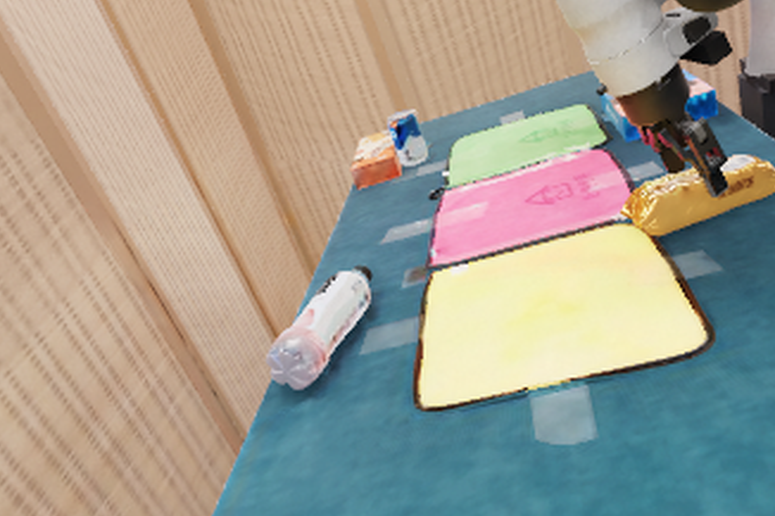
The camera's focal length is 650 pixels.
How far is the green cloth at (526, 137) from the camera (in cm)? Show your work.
Real size ≈ 35.5 cm
Endpoints: (418, 170), (593, 118)
Size in pixels = √((593 - 418)² + (170 - 118)²) = 183 px
Distance from the camera = focal length · real size / size in pixels = 650 · 35.5 / 183 = 126.1 cm
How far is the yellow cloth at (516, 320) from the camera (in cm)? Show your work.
Real size ≈ 28.2 cm
Endpoints: (425, 343), (676, 282)
Size in pixels = √((676 - 425)² + (343 - 282)²) = 258 px
Distance from the camera = focal length · real size / size in pixels = 650 · 28.2 / 258 = 71.0 cm
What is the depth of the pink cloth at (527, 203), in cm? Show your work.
Real size ≈ 29.7 cm
Endpoints: (435, 227), (625, 178)
Size in pixels = √((625 - 435)² + (227 - 178)²) = 196 px
Distance from the camera = focal length · real size / size in pixels = 650 · 29.7 / 196 = 98.5 cm
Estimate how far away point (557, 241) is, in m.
0.861
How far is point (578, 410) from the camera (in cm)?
57.9
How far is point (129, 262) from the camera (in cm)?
116.0
